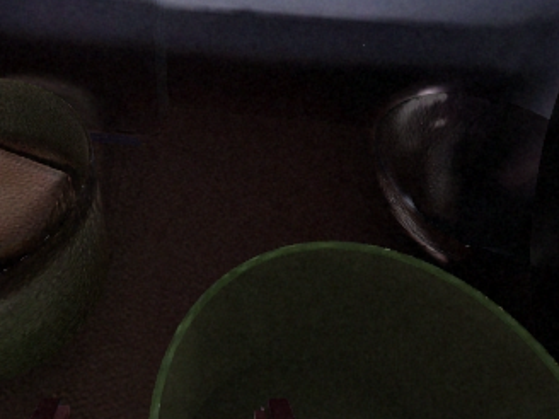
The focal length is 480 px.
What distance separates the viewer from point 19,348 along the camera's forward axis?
17.3 centimetres

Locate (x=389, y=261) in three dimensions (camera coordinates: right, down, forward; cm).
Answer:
(3.2, 1.5, 15.5)

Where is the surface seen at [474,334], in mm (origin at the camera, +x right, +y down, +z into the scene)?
(55, 36, 157)

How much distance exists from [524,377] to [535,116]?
0.18 m

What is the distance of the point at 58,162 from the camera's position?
0.22 metres

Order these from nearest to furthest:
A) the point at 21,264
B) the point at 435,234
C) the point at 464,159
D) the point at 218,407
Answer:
the point at 21,264 → the point at 218,407 → the point at 435,234 → the point at 464,159

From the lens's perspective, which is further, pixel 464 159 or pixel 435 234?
pixel 464 159

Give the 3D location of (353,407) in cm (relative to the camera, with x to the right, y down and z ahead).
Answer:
(2.7, 7.7, 20.5)

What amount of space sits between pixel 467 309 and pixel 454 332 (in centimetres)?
1.3

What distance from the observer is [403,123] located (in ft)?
0.92

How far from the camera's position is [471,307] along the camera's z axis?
15.2cm

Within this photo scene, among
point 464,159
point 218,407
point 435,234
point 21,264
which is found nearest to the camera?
point 21,264

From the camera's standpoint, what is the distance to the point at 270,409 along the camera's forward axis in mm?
97

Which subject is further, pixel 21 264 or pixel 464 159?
pixel 464 159

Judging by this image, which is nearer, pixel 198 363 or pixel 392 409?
pixel 198 363

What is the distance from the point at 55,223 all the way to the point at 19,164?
35 mm

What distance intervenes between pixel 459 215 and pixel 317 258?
0.476ft

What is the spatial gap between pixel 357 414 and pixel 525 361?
0.257 ft

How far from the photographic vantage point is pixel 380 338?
187mm

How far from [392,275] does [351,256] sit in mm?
14

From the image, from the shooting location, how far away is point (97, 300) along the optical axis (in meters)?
0.21

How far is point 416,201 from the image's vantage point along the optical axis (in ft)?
0.91

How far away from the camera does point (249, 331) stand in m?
0.18
